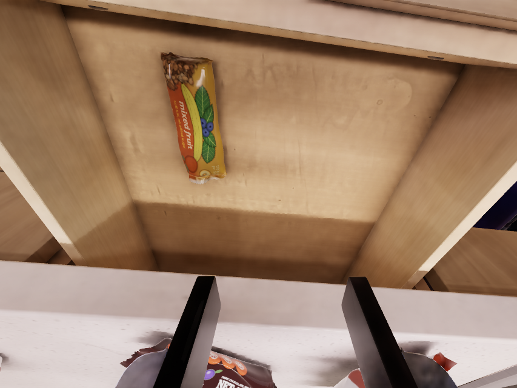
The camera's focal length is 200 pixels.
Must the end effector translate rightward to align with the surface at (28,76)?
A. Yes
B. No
B
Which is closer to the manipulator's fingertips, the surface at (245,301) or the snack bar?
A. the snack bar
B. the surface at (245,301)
B
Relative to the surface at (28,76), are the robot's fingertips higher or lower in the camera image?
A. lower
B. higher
A
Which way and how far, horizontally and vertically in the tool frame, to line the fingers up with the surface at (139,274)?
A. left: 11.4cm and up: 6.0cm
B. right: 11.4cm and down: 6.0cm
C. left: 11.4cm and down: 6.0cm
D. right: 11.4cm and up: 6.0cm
C
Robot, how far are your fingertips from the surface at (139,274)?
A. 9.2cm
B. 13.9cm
B
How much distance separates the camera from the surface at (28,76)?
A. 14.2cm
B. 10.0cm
A
